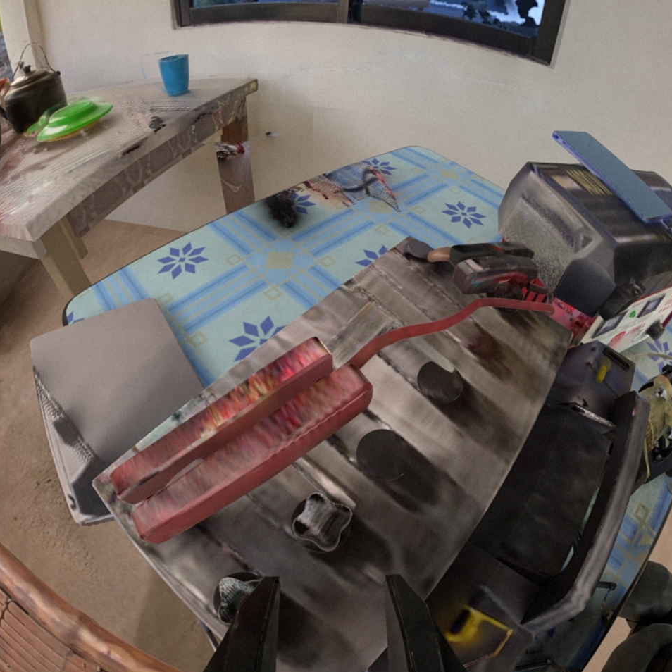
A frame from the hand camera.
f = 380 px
In the photo, the red clamp at x=254, y=412 is found to the left of the gripper.
Looking down the gripper's axis, the fingertips are behind the red clamp at x=254, y=412 by 4 cm.
The Euclidean distance from the gripper fingertips to the spot at pixel x=368, y=550 is 3 cm.
